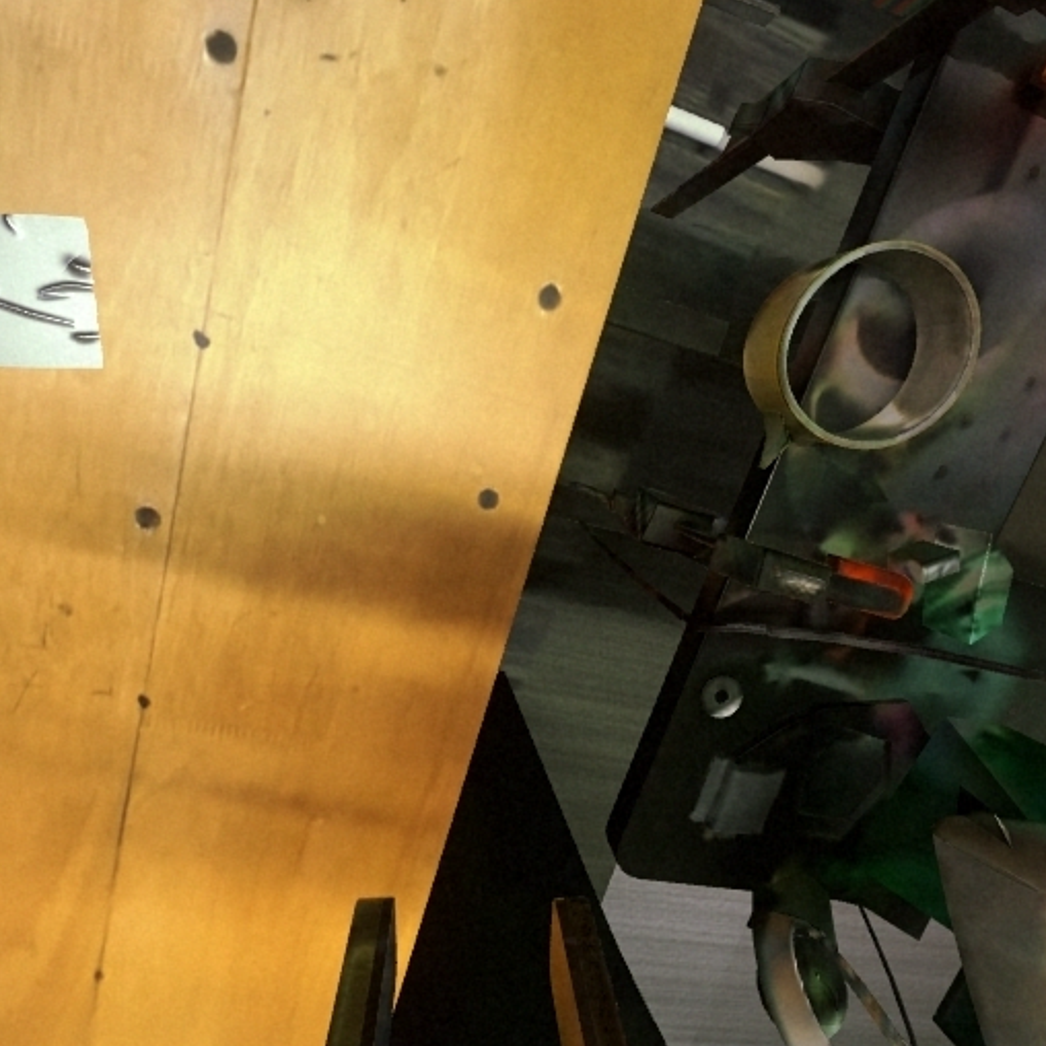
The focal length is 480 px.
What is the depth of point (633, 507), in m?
0.294
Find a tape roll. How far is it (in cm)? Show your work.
Pixel: (939, 381)
Endpoints: (845, 251), (880, 448)
Size in the image = sqrt((880 - 845)^2 + (448 - 251)^2) = 200 px
True size: about 8.2 cm
Depth = focal length * true size / size in the image = 480 * 8.2 / 200 = 19.7 cm
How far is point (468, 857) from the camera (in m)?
0.695
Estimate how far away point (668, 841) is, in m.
0.275
